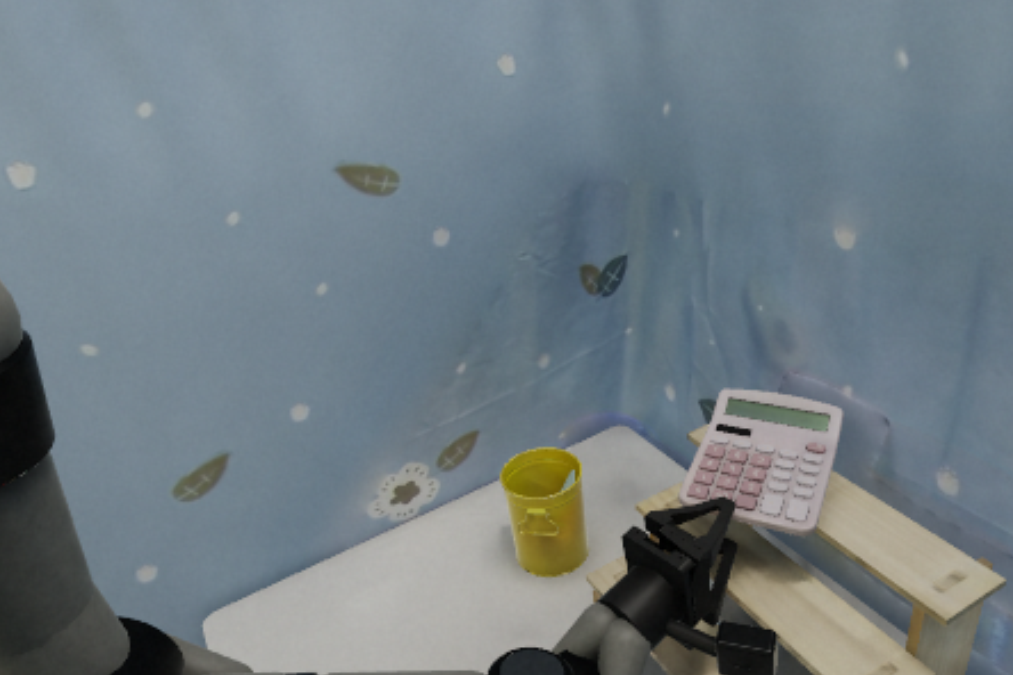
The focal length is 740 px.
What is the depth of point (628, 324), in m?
1.018
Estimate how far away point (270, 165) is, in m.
0.739
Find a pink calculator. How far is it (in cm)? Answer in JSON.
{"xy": [767, 461], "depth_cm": 68.9}
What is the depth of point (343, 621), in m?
0.842
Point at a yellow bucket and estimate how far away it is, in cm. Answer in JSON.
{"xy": [544, 532], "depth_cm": 82.8}
